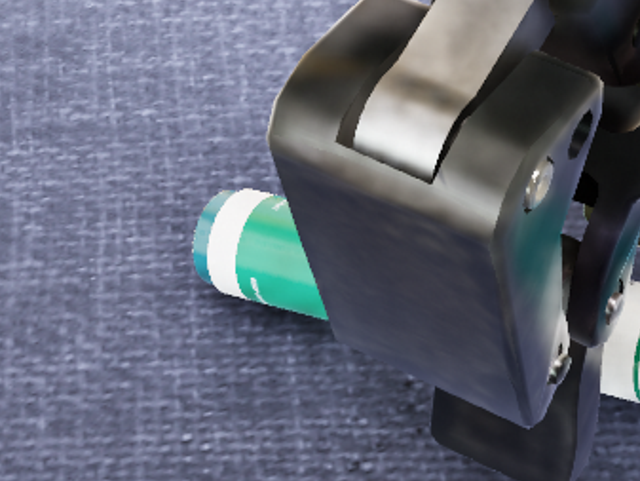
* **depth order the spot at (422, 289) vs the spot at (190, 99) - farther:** the spot at (190, 99)
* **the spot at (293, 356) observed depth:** 37.0 centimeters
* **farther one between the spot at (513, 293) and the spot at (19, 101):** the spot at (19, 101)
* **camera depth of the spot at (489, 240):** 22.6 centimeters
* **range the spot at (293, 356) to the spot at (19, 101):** 9.4 centimeters
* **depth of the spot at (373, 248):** 24.4 centimeters
